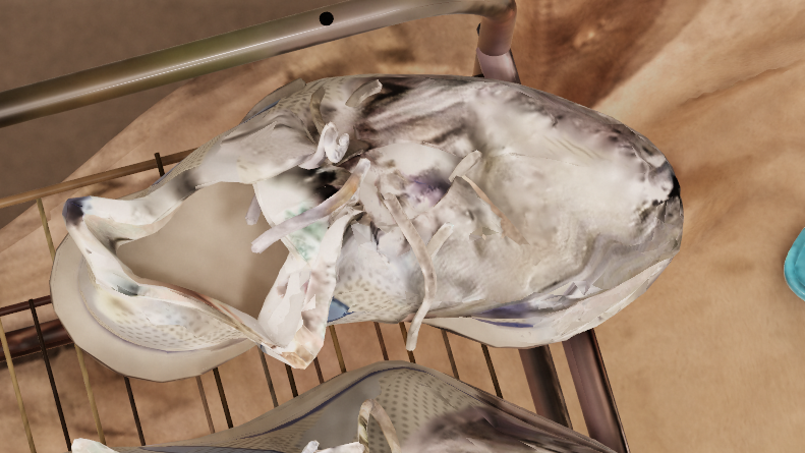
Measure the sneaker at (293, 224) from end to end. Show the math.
Physical span ≈ 24.9 cm
Endpoints: (58, 246), (680, 188)
Span in pixels = √((680 − 58)² + (246 − 188)²) = 625 px
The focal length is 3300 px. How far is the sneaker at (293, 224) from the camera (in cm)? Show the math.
Depth = focal length × physical span / span in pixels = 3300 × 24.9 / 625 = 131.5 cm
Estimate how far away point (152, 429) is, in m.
1.665
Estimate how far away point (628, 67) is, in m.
1.681
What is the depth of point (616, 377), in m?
1.667
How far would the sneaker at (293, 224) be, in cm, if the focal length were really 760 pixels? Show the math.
Depth = focal length × physical span / span in pixels = 760 × 24.9 / 625 = 30.3 cm
